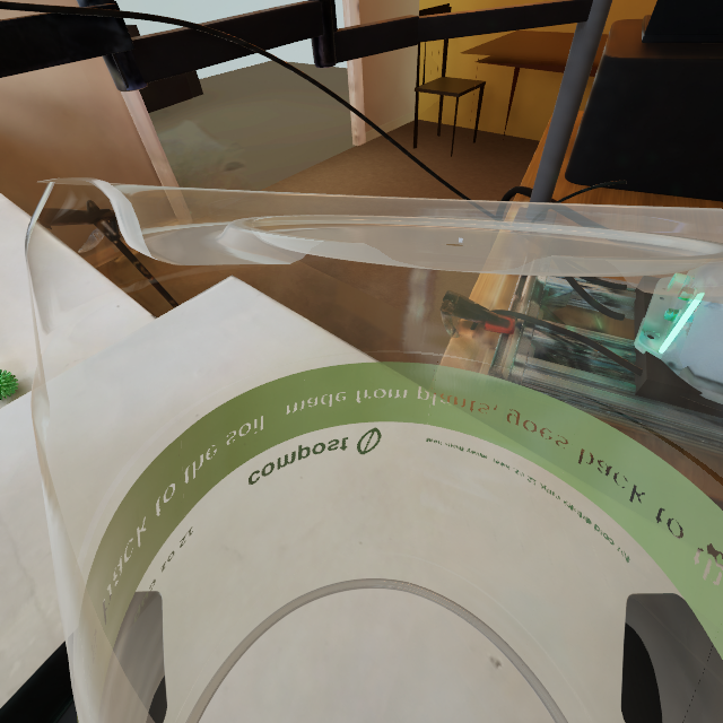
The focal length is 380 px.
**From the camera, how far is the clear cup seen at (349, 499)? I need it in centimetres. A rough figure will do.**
9

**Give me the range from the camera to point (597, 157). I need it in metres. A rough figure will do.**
0.79

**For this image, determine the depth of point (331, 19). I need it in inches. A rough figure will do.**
16

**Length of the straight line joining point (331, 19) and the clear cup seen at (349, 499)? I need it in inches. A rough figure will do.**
20

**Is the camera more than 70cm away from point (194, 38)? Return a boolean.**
False

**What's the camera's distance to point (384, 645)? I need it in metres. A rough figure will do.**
0.13

